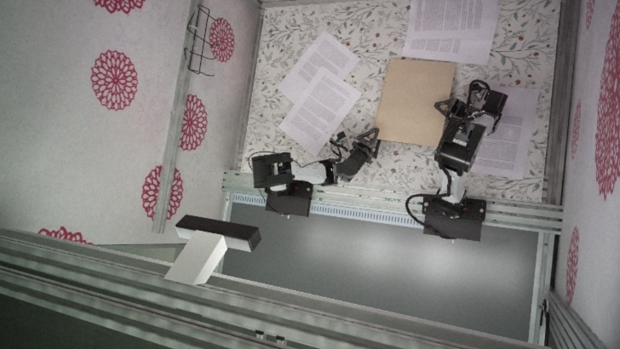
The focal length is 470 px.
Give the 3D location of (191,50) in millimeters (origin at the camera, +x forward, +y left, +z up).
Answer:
(1630, 417, 435)

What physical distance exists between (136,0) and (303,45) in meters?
0.678

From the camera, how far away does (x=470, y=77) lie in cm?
159.3

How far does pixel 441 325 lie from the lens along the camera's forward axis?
0.659m

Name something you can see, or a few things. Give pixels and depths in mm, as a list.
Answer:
- white printed paper (330, 47): 1819 mm

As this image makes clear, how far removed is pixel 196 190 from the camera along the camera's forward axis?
1782 mm

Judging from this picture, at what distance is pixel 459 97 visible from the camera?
160.0 centimetres

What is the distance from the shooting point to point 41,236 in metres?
0.998

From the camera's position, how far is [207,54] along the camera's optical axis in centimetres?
175.6

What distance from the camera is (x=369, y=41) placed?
1758mm

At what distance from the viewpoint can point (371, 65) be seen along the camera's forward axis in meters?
1.742

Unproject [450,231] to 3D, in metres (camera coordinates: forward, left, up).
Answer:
(1.537, -0.464, -0.189)

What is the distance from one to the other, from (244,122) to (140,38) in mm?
601

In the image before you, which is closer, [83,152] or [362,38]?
[83,152]

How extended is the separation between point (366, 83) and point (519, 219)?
70.8cm

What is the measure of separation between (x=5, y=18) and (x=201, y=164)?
2.771ft

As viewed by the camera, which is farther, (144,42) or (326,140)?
(326,140)

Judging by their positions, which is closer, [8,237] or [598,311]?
[598,311]
